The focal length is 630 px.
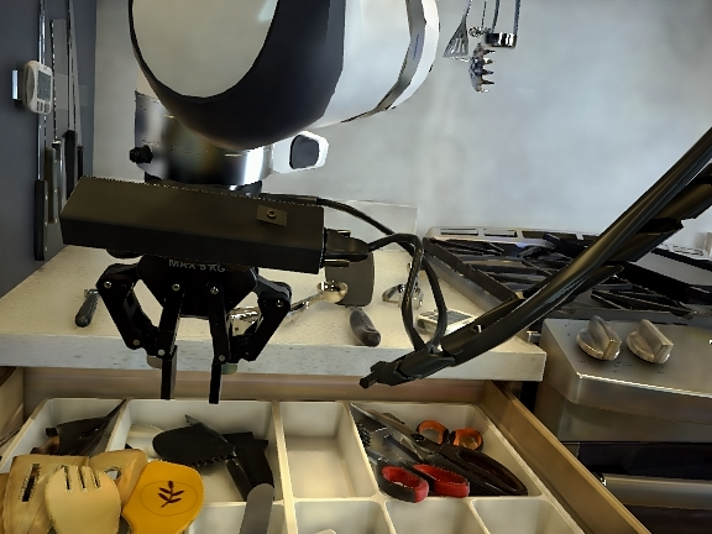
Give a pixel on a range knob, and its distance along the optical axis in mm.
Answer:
[658,344], 764 mm

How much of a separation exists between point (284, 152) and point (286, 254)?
0.346ft

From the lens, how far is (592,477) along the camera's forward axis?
0.635 meters

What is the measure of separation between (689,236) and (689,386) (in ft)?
3.094

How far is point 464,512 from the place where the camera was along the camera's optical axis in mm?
641

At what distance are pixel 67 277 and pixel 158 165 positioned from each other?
23.49 inches

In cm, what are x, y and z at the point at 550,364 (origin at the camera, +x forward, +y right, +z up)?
(79.2, 24.6, -12.3)

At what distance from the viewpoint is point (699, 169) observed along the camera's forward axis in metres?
0.225

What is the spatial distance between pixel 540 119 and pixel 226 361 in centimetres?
115.3

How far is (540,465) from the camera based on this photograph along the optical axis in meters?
0.720

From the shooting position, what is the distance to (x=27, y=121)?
0.825 m

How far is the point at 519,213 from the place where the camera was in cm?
145.5

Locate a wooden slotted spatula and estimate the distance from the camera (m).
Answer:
[94, 518], 0.536 m

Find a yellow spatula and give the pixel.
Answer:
(165,487)

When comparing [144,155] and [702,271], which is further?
[702,271]

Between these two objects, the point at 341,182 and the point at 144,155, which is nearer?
the point at 144,155

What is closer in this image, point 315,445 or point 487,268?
point 315,445

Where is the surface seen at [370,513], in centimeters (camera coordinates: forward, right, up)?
(62.7, 1.4, -24.7)

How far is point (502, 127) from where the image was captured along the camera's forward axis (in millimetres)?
1400

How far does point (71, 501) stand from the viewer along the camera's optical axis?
54.9cm
